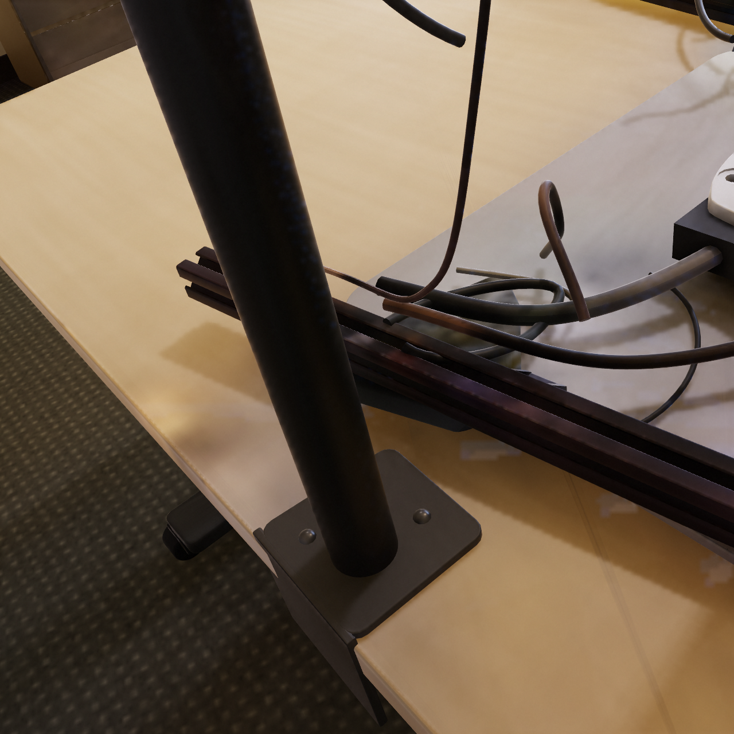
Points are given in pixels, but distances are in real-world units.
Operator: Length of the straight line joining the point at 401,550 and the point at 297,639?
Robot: Around 888 millimeters
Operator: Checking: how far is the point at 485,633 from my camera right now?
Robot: Around 333 millimeters
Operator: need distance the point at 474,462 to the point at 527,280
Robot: Around 113 millimeters
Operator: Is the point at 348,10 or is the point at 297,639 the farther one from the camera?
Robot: The point at 297,639
